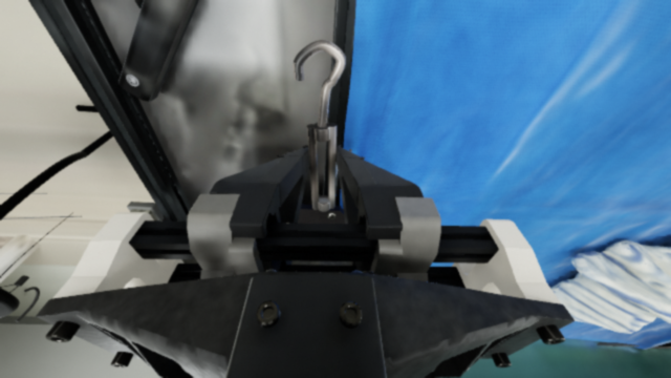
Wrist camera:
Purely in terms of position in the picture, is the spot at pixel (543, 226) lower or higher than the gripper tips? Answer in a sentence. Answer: In the picture, the spot at pixel (543, 226) appears lower than the gripper tips.
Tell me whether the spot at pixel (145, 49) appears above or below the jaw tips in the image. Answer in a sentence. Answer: The spot at pixel (145, 49) appears above the jaw tips in the image.
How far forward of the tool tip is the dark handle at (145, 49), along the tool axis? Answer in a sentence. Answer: The dark handle is 1.4 inches ahead.
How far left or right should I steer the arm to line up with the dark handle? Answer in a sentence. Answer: I'd say 4.3 inches left.
